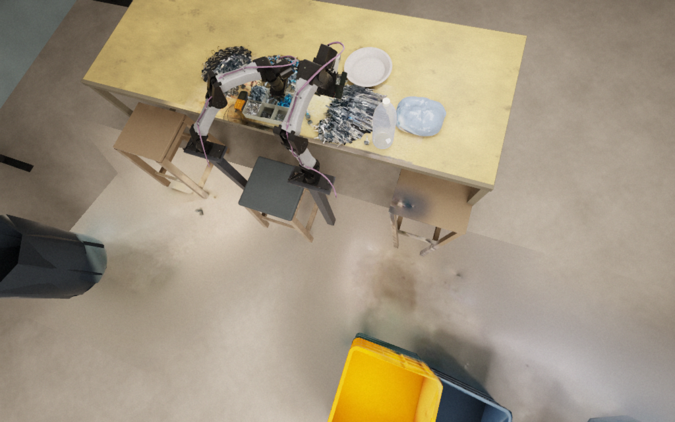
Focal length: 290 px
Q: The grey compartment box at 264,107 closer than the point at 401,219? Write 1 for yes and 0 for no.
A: 1
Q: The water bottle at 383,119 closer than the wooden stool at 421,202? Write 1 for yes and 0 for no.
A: 1
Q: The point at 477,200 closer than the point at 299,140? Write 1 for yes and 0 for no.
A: 0
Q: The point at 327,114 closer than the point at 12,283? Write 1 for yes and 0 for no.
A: 1
